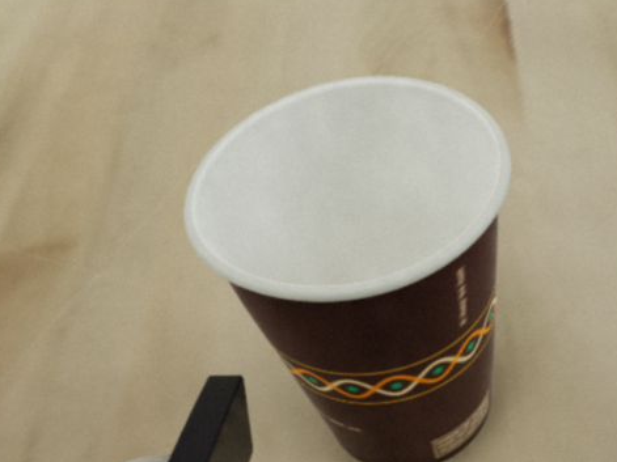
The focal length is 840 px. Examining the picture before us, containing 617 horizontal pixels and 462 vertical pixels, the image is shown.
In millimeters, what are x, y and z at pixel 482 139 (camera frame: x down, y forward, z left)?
(-26, 238, -50)

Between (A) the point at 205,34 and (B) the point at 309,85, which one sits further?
(A) the point at 205,34

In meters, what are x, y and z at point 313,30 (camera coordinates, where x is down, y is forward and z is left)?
(-0.115, 0.503, -0.004)

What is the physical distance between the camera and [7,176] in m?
0.465

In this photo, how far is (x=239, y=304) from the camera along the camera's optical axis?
358mm

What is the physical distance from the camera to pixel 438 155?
0.264 m

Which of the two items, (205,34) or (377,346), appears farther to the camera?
(205,34)

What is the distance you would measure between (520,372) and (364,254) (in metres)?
0.071

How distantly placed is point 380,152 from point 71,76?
0.301 meters

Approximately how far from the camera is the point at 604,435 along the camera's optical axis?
27.0 cm

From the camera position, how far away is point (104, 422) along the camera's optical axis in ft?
1.084

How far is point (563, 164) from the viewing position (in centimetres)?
37.2

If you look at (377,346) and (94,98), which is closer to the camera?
(377,346)

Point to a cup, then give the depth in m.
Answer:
(300,216), 0.282 m

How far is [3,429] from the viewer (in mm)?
340

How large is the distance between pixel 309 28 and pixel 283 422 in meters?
0.272

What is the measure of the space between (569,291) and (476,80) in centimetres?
15.3

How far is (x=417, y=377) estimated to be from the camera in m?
0.236
